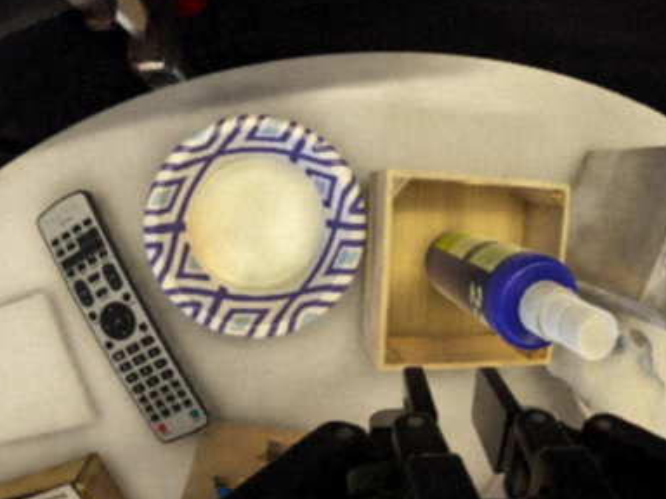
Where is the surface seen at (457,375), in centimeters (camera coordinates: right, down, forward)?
(10.4, 10.4, 38.2)

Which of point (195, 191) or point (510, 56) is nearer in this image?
point (195, 191)

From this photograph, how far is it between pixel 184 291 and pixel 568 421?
36.3cm

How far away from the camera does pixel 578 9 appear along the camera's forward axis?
3.569 feet

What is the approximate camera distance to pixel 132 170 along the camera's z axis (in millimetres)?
338

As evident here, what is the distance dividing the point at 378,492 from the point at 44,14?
0.254 m

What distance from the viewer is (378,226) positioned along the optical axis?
0.315 m

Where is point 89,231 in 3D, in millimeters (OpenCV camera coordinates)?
(-176, -17, 318)

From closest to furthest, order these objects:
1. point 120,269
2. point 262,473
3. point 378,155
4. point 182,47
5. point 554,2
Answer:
1. point 262,473
2. point 120,269
3. point 378,155
4. point 182,47
5. point 554,2

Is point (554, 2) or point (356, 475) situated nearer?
point (356, 475)

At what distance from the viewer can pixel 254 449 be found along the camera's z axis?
0.333 metres

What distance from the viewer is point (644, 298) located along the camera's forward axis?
0.245m

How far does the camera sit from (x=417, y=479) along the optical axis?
85 mm

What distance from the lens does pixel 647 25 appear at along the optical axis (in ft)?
3.634

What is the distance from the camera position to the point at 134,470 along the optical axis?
1.208ft

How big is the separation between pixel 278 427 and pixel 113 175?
239 millimetres

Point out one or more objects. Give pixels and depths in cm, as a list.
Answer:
- blue spray bottle (488, 267): 25.0 cm
- patterned paper plate (241, 203): 34.5 cm
- silver black remote (89, 279): 32.2 cm

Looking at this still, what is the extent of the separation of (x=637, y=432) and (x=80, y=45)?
4.141ft
